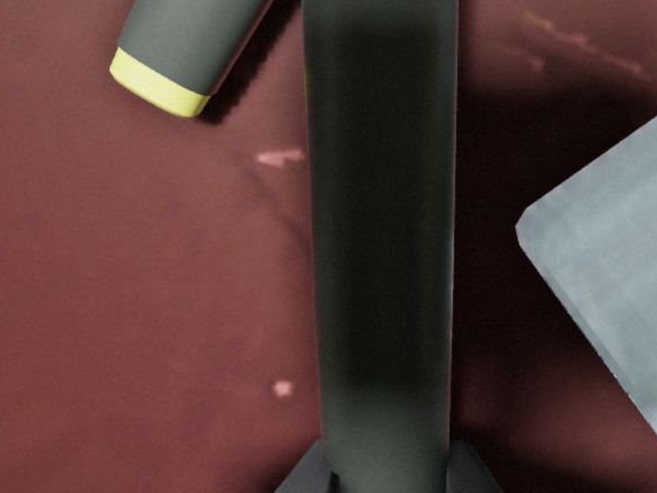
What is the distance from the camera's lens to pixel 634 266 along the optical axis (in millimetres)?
78

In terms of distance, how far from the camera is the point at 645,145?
8.6 centimetres

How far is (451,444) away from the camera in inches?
4.16

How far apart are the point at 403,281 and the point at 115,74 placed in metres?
0.039

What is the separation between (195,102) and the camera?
0.314 feet

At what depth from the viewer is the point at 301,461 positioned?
0.331ft

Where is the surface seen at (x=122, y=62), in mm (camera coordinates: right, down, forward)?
(-22, -20, 94)

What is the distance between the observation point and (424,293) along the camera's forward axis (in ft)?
0.283

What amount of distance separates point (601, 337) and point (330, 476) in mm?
35

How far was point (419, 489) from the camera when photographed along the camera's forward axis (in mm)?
96

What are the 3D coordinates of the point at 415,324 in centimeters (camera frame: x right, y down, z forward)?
(0.9, 0.8, 8.8)

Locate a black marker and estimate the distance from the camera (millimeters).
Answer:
[371, 245], 84 millimeters

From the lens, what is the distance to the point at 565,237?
83mm

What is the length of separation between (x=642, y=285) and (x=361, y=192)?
28 mm

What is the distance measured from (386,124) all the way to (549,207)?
21 millimetres
